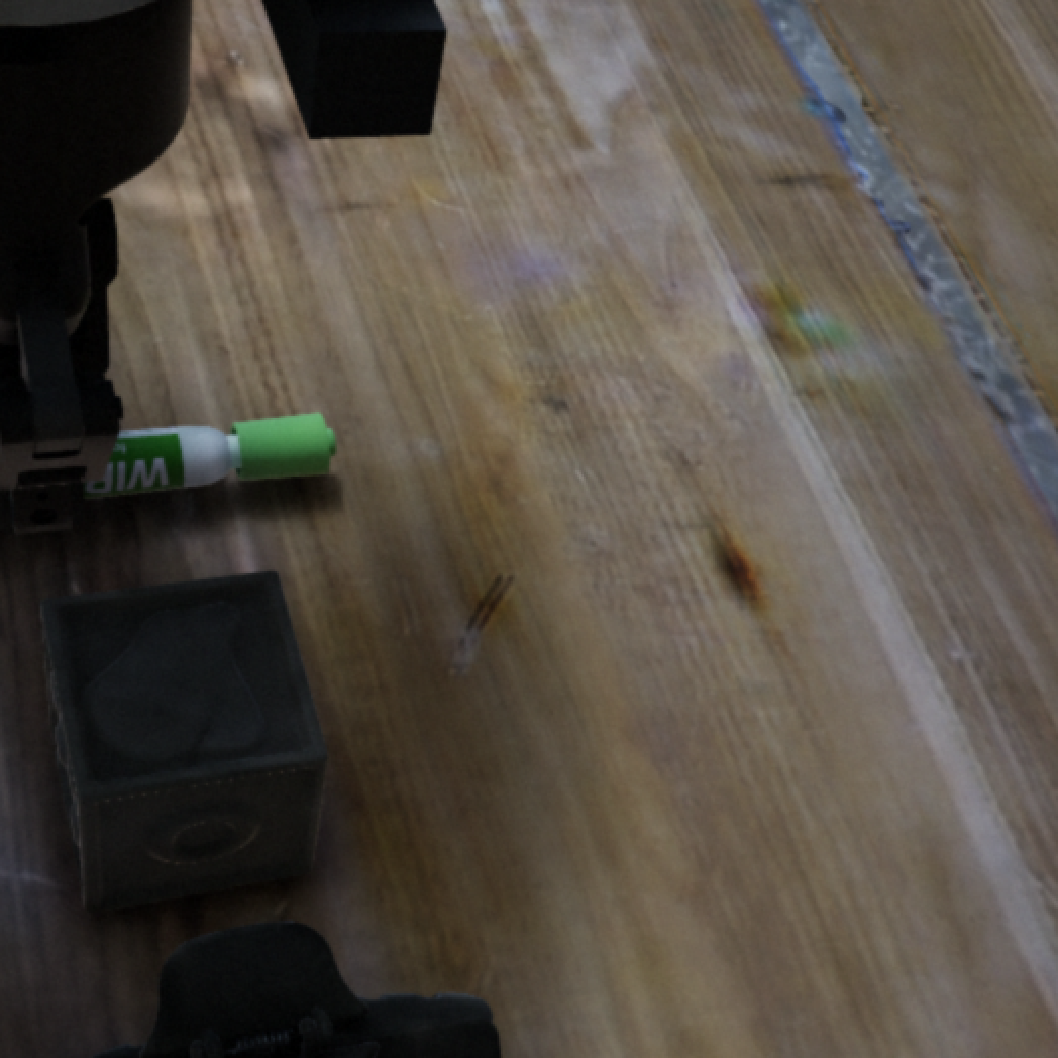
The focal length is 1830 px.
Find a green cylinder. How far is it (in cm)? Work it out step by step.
Position in the image: (269, 443)
Edges: (240, 452), (335, 441)
Size in pixels = √((335 - 240)² + (452 - 441)²) = 96 px
Real size ≈ 2.7 cm
Distance from the camera = focal length · real size / size in pixels = 1830 · 2.7 / 96 = 51.5 cm
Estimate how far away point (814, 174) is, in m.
0.644
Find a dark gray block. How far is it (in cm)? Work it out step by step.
Position in the image: (146, 721)
Edges: (160, 583), (216, 890)
Size in pixels = √((216 - 160)² + (890 - 583)²) = 312 px
Real size ≈ 7.4 cm
Distance from the camera = focal length · real size / size in pixels = 1830 · 7.4 / 312 = 43.4 cm
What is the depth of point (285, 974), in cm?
37.6
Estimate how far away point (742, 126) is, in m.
0.650
